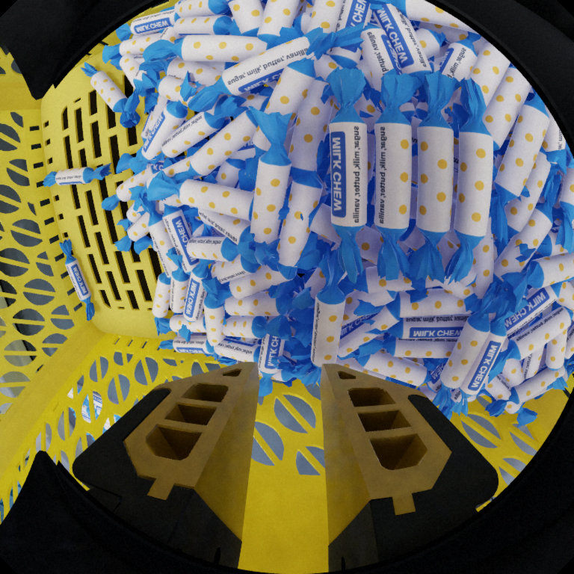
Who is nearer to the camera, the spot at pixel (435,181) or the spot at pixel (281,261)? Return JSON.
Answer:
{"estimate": "spot at pixel (435,181)"}
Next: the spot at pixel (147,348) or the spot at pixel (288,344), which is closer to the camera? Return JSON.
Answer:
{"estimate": "spot at pixel (288,344)"}
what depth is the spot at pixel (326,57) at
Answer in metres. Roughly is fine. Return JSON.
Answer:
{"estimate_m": 0.07}
